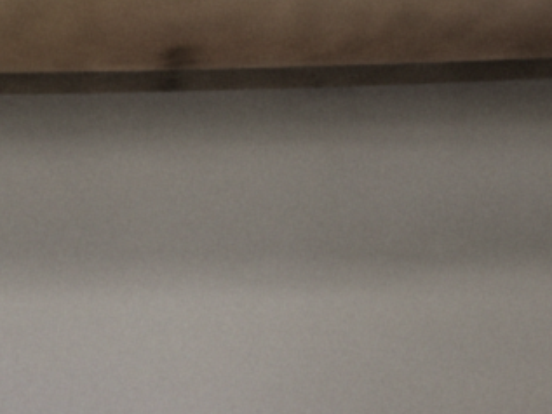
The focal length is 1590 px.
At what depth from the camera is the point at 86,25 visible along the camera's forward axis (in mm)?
116

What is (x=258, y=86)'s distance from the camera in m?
0.138

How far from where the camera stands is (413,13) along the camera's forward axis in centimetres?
11.8

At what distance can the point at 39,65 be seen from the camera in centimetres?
11.9

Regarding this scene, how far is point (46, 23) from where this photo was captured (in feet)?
0.379

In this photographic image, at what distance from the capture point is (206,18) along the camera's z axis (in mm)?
117

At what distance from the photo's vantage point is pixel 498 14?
0.120 metres

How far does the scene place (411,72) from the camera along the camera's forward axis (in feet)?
0.458
